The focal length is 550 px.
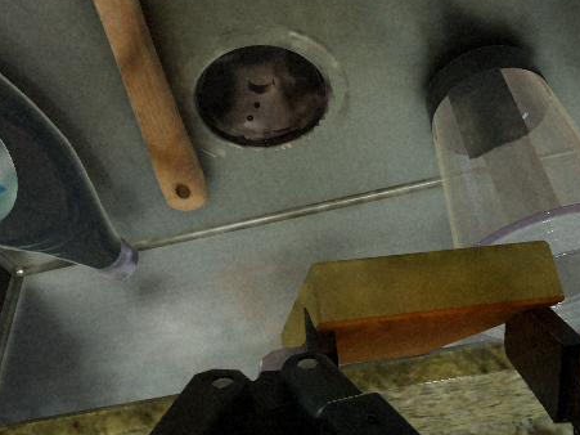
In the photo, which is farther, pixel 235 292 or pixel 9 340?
pixel 9 340

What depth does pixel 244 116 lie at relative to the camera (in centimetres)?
39.1

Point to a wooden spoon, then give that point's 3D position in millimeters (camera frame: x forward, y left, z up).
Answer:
[140, 59], at (294, 79, 84)

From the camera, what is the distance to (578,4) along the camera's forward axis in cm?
30.9

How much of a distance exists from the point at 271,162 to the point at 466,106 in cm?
15.2

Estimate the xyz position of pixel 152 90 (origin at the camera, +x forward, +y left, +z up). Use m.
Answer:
(0.313, 0.078, 0.072)

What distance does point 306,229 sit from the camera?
43.4 centimetres

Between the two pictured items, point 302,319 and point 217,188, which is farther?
point 217,188

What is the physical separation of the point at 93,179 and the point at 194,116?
0.098 m

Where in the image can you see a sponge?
(453, 303)

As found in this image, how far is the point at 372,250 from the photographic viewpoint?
0.407 m

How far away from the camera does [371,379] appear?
0.358 meters

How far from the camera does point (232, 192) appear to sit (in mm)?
427

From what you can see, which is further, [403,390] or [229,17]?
[403,390]

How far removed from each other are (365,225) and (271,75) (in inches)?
5.25

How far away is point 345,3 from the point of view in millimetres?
305

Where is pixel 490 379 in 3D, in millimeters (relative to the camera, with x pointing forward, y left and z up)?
(349, -129, -104)

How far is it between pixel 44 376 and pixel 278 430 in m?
0.364

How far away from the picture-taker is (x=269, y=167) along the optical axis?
16.10 inches
